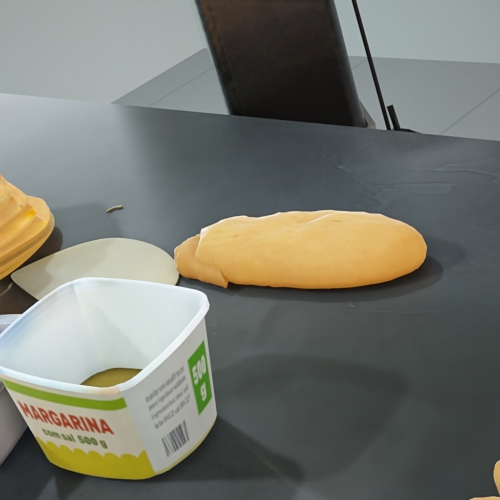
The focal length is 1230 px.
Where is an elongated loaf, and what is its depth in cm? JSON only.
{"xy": [342, 263], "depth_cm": 77.8}
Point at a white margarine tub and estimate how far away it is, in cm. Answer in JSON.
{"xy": [80, 400], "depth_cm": 63.4}
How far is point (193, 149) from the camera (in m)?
1.076
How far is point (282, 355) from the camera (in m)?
0.745
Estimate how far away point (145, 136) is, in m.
1.136
